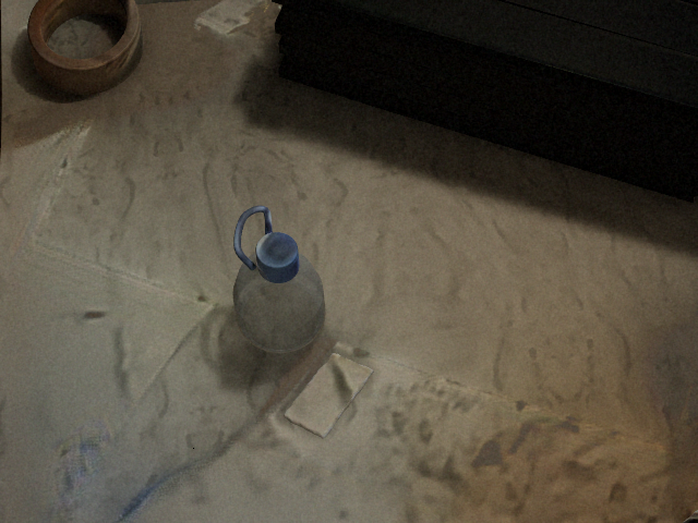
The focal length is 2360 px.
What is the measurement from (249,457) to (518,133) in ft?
1.235

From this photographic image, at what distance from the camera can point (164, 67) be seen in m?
2.145

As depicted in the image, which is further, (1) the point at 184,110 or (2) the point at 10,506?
(1) the point at 184,110

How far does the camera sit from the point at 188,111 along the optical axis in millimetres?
2124

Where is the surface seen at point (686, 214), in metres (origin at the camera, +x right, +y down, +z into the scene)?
(0.296, -0.042, 2.066)

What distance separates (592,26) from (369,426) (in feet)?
1.263

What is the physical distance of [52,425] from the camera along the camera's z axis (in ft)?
6.507

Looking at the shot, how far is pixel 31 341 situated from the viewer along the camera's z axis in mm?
2021

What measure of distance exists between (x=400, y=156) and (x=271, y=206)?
126 millimetres

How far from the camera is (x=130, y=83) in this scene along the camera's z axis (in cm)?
213.7

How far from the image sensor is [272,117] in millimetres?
2121

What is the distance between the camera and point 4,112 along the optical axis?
212.6 cm

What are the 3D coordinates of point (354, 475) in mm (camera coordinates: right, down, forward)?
(5, 178, 1957)

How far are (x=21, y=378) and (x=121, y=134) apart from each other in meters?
0.251

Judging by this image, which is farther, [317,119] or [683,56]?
[317,119]

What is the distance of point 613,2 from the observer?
6.525ft
